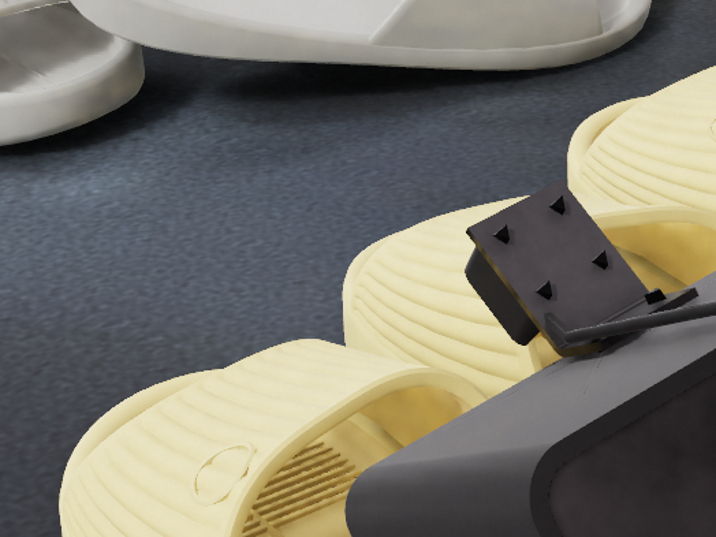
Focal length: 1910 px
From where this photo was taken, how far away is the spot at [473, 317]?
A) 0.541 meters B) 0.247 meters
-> A
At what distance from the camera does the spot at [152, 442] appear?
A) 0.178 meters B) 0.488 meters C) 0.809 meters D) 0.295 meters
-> B
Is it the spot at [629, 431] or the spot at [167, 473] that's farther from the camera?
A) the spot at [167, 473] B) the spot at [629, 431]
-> A
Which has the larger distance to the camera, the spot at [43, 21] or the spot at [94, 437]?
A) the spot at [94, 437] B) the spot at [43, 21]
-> B
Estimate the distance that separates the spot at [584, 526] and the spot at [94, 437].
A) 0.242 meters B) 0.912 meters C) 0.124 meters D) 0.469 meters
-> A
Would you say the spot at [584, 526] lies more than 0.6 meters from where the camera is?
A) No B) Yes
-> A
